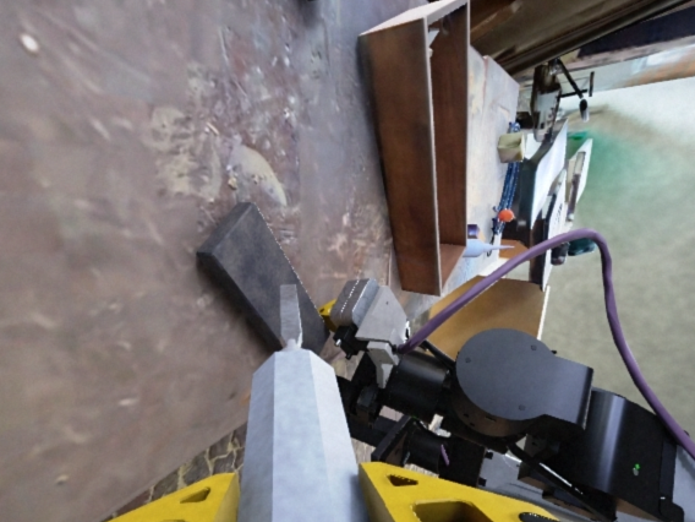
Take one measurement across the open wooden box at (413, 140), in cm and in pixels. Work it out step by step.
Actual size ≈ 33.6 cm
Endpoints: (413, 8), (413, 291)
Apparent size = 291 − 8 = 283 px
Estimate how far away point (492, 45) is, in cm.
121.6
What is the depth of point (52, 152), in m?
0.192
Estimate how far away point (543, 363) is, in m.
0.215
